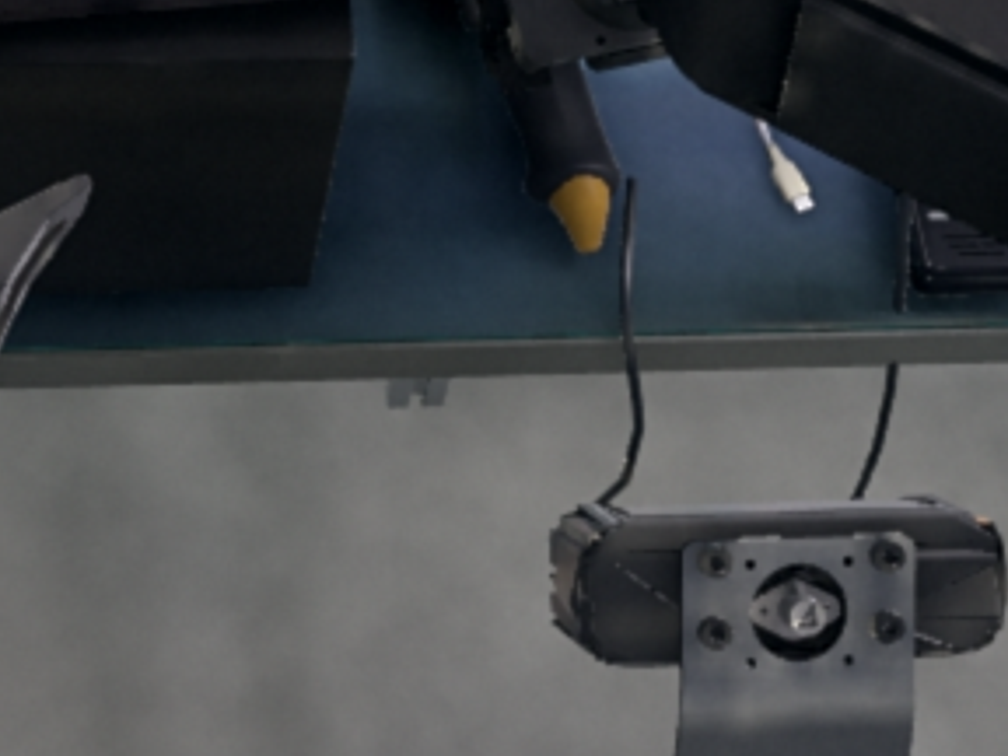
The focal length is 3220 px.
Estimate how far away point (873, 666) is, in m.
0.679
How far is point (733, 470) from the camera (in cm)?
228.0
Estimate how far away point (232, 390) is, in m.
2.259
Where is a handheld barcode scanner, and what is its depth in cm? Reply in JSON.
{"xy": [568, 162], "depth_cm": 136.7}
